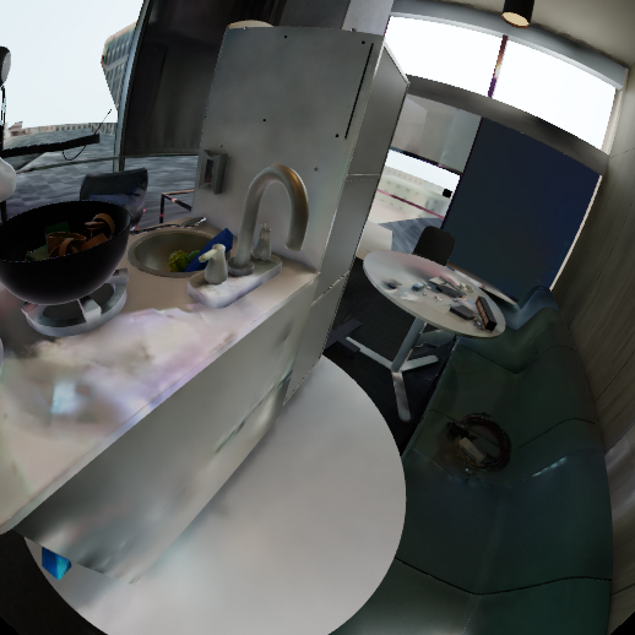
Question: Along the viewing direction, how far away is pixel (227, 288)?
Options: 35 cm | 58 cm | 13 cm | 21 cm
Answer: 35 cm

Question: Along the viewing direction, how far away is pixel (258, 189)?
Options: 20 cm | 32 cm
Answer: 32 cm

Question: Along the viewing direction, how far away is the toy kitchen at pixel (129, 433)?
Options: 20 cm | 36 cm
Answer: 20 cm

Question: Along the viewing direction, how far away is pixel (611, 403)?
Options: 140 cm | 90 cm | 219 cm | 57 cm
Answer: 90 cm

Question: Along the viewing direction, how far away is pixel (28, 288)?
Options: 18 cm | 11 cm
Answer: 18 cm

Question: Along the viewing direction, how far away is pixel (250, 444)?
Options: 21 cm | 57 cm | 34 cm
Answer: 57 cm

Question: Estimate the distance from the camera to pixel (503, 456).
Options: 114 cm | 56 cm
Answer: 114 cm

Question: Roughly how far is the toy kitchen at pixel (129, 433) from pixel (258, 189) in the actual scene?
Options: 47 cm | 17 cm | 28 cm | 78 cm
Answer: 28 cm

